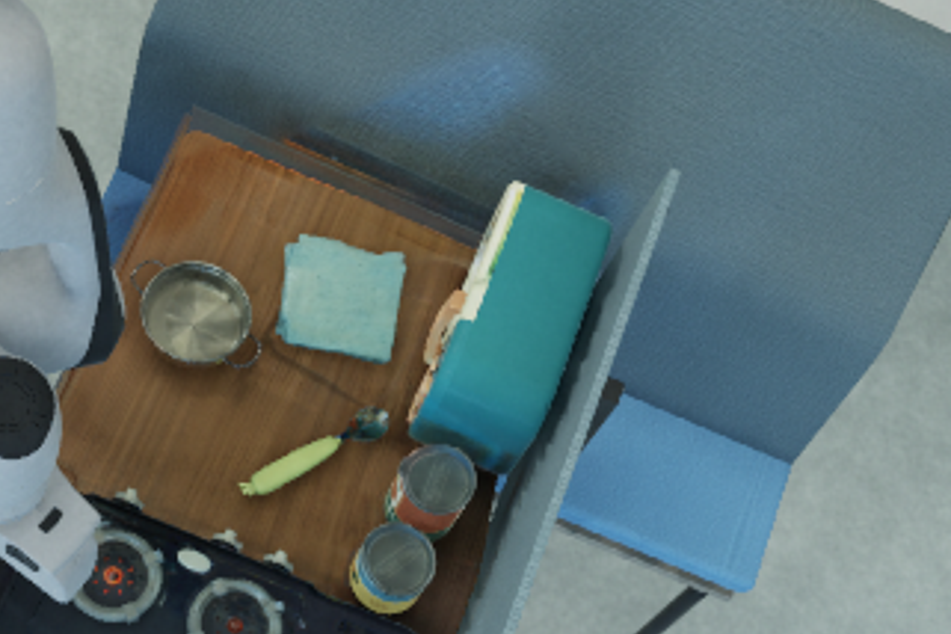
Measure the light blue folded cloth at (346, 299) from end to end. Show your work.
Real span ~ 10.8 cm
Edge pixels: (281, 289), (396, 308)
Span in the image = sqrt((396 - 281)**2 + (308 - 289)**2) = 117 px
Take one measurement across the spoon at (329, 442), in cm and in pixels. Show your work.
Real span ~ 15.1 cm
Edge pixels: (240, 486), (387, 415)
Span in the image = sqrt((387 - 240)**2 + (486 - 415)**2) = 163 px
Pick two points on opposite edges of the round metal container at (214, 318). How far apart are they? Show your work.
Real span ~ 10.0 cm
Edge pixels: (142, 317), (251, 310)
Span in the image = sqrt((251 - 142)**2 + (317 - 310)**2) = 109 px
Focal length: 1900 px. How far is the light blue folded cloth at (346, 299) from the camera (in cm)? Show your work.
Depth = focal length * real span / span in the image = 1900 * 10.8 / 117 = 175.4 cm
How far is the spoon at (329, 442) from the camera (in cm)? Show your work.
Depth = focal length * real span / span in the image = 1900 * 15.1 / 163 = 176.0 cm
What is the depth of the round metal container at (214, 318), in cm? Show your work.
Depth = focal length * real span / span in the image = 1900 * 10.0 / 109 = 174.3 cm
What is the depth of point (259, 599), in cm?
160.8
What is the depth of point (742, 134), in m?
1.816
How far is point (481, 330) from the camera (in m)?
1.611
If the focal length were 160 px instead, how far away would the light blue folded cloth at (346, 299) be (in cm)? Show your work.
Depth = focal length * real span / span in the image = 160 * 10.8 / 117 = 14.8 cm
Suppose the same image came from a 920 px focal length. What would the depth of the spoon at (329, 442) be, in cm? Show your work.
Depth = focal length * real span / span in the image = 920 * 15.1 / 163 = 85.2 cm
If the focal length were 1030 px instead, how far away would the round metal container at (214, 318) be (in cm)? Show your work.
Depth = focal length * real span / span in the image = 1030 * 10.0 / 109 = 94.5 cm
